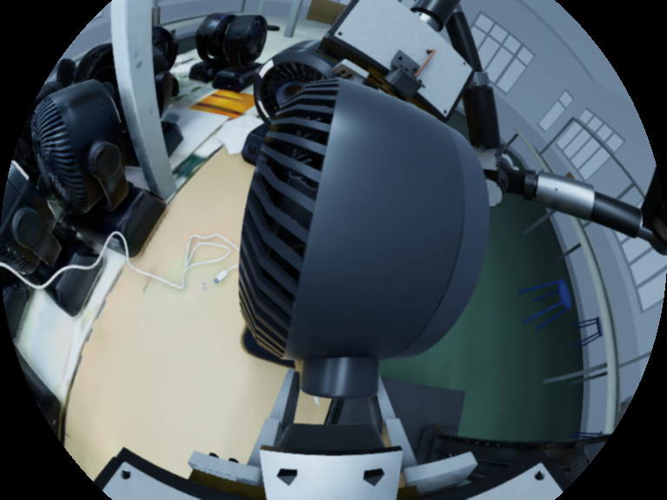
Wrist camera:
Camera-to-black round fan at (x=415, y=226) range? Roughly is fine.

Roughly 7 centimeters

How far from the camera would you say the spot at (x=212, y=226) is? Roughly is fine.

Roughly 35 centimeters

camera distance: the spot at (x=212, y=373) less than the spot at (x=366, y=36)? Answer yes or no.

No

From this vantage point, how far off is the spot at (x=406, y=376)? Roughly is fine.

Roughly 107 centimeters

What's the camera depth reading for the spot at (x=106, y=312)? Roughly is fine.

Roughly 22 centimeters

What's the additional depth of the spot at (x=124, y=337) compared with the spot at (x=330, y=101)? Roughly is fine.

Roughly 15 centimeters

